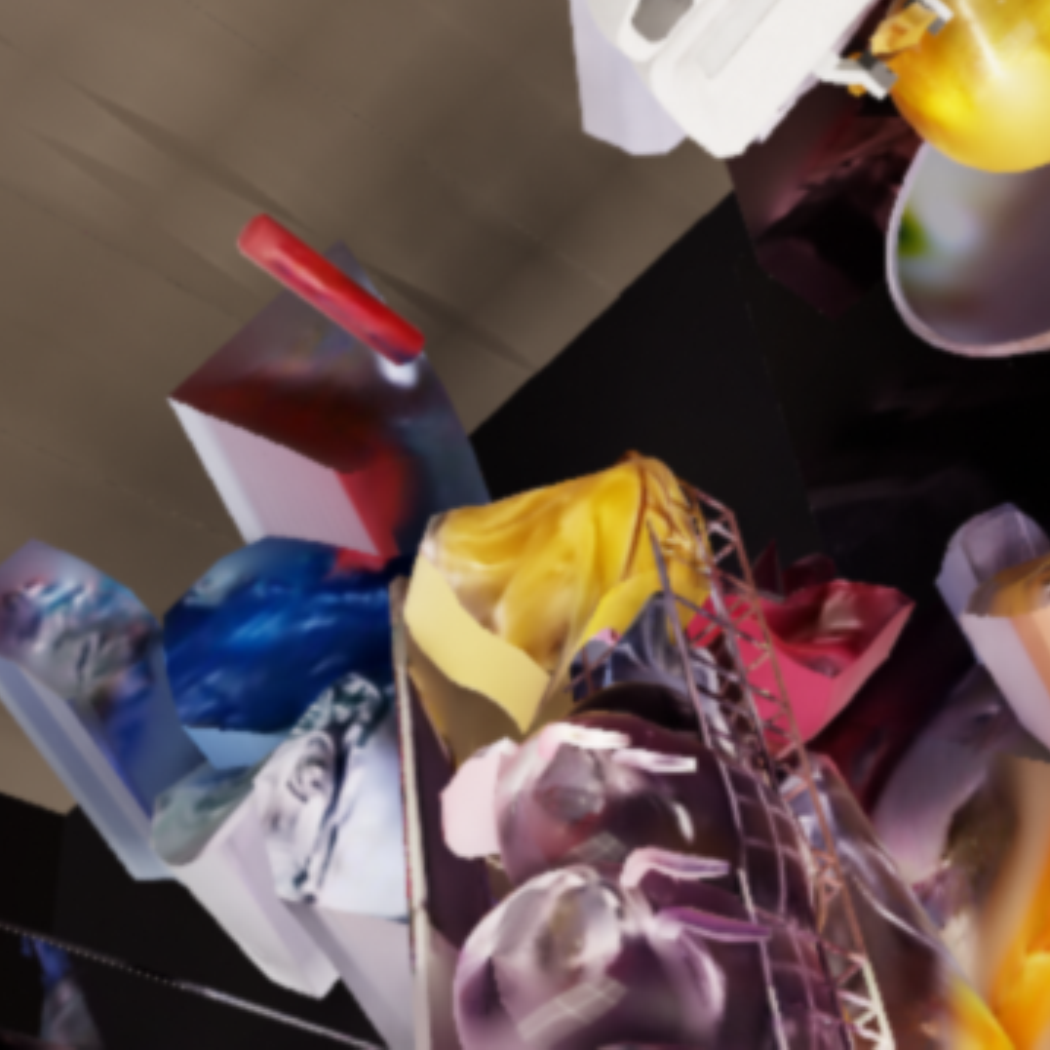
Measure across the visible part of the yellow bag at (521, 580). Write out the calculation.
True span ≈ 18.2 cm
Opposite edges: (436, 666), (643, 459)
Apparent span = √((643 − 436)² + (666 − 459)²) = 293 px
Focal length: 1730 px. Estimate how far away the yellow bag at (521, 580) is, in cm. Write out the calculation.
Distance = focal length × true span / apparent span = 1730 × 18.2 / 293 = 107.5 cm
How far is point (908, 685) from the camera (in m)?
1.36
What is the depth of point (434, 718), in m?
1.07
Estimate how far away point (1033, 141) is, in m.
0.91
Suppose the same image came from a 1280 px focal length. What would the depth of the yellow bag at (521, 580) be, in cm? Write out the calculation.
Distance = focal length × true span / apparent span = 1280 × 18.2 / 293 = 79.5 cm
